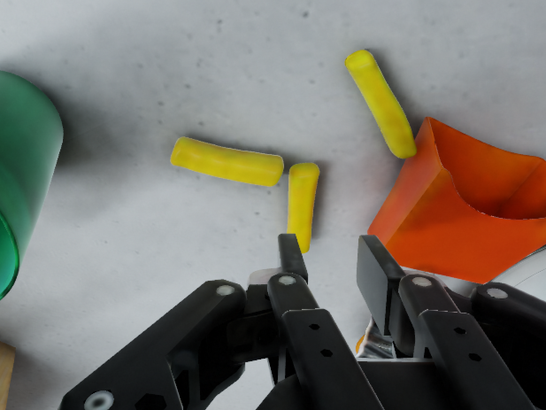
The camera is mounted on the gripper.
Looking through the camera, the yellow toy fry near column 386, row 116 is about 0.189 meters away.
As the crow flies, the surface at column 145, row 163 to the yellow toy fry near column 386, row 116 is 0.116 meters.
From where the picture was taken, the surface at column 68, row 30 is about 0.164 meters away.
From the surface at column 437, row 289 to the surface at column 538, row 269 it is 0.150 meters.
